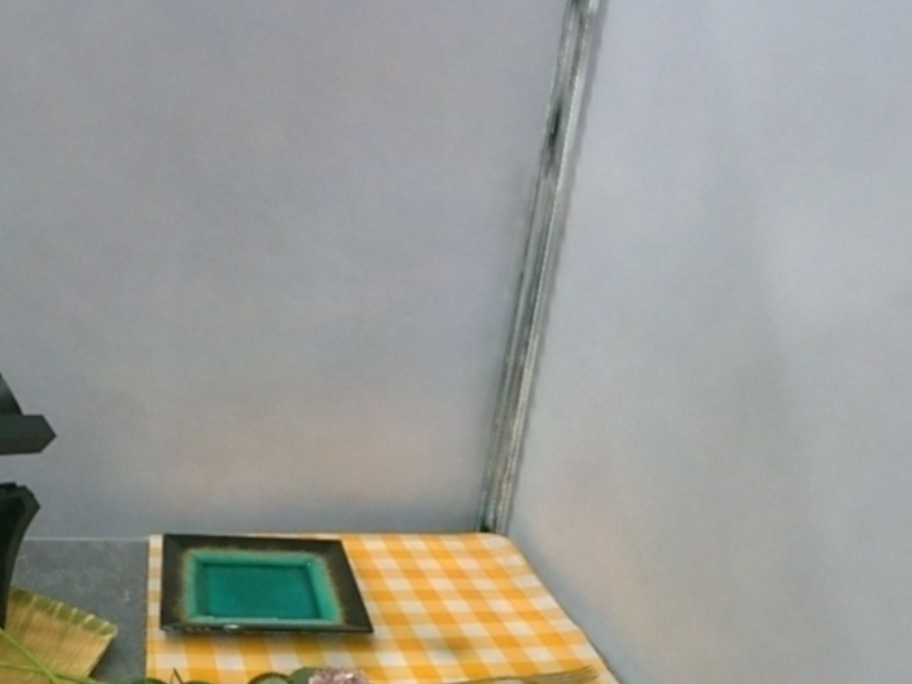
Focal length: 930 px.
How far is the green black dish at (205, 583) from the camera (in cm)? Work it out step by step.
Real size ~ 20.7 cm
Edge pixels: (160, 581), (358, 588)
Size in pixels = sqrt((358 - 160)**2 + (588 - 581)**2) = 198 px
Distance from the camera = focal length * real size / size in pixels = 930 * 20.7 / 198 = 97.2 cm
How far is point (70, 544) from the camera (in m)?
1.06
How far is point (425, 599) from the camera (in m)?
1.03
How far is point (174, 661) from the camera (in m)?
0.86
